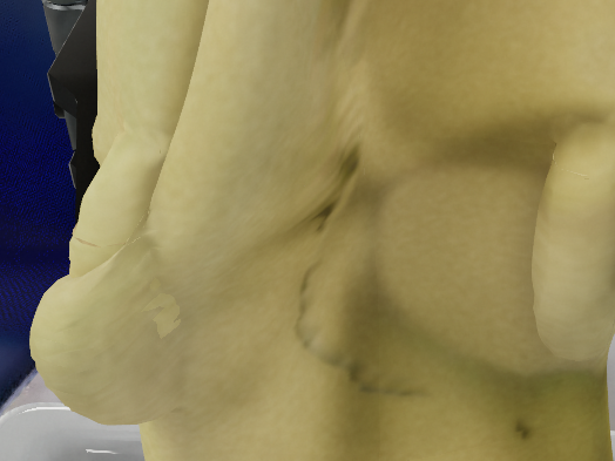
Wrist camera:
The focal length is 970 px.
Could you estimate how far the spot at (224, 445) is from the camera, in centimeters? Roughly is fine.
13 centimeters

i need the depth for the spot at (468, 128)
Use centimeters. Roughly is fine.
12 centimeters

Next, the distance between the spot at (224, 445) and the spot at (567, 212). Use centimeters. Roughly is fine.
6 centimeters

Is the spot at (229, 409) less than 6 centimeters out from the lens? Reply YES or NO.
NO

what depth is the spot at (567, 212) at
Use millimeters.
110 millimeters

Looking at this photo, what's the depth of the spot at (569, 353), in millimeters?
121 millimeters

